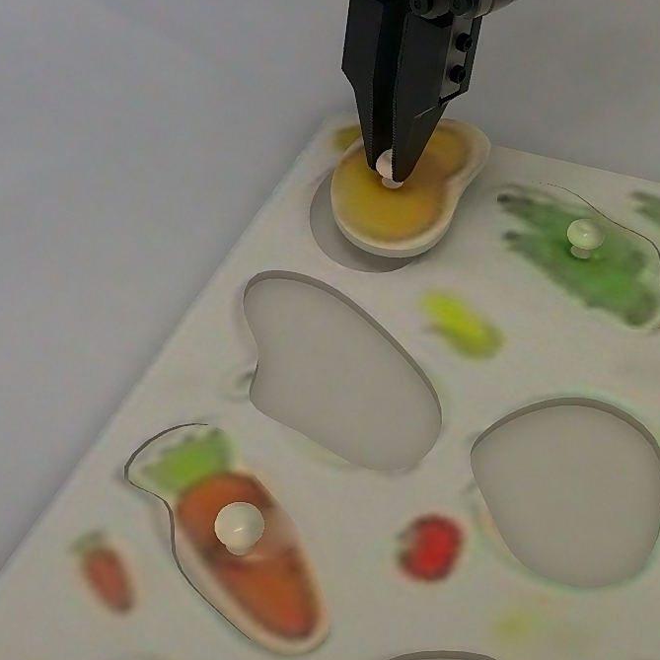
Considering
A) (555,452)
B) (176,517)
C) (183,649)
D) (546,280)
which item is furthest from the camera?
(546,280)

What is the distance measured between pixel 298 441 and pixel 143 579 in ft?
0.18

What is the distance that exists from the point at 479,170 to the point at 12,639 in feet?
0.69

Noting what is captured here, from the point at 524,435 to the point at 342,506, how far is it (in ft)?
0.19

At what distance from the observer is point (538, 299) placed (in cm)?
33.1

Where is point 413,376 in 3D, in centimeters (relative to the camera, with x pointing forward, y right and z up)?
(31.2, 2.4, -1.3)

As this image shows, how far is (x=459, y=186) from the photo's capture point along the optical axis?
354 mm

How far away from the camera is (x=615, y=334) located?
32.1 centimetres

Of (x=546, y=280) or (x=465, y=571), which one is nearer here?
(x=465, y=571)

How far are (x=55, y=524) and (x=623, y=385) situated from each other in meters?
0.16

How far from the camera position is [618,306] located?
1.081 ft

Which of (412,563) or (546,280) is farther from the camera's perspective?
(546,280)

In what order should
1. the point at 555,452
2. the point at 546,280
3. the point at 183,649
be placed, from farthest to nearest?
the point at 546,280 → the point at 555,452 → the point at 183,649

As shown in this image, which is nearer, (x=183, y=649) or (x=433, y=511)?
(x=183, y=649)

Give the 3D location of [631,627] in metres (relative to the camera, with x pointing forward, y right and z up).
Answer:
(0.252, 0.070, -0.069)

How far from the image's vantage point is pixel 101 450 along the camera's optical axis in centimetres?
28.5

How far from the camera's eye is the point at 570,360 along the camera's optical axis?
0.31m

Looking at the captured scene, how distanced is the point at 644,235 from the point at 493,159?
6.1 cm

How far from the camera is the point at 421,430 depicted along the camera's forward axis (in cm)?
29.7

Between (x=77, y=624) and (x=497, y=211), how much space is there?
191mm

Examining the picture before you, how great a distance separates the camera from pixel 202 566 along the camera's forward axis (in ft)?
0.86

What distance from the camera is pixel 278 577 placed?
25.9 centimetres

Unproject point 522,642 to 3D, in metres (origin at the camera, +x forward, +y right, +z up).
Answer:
(0.249, 0.044, -0.071)
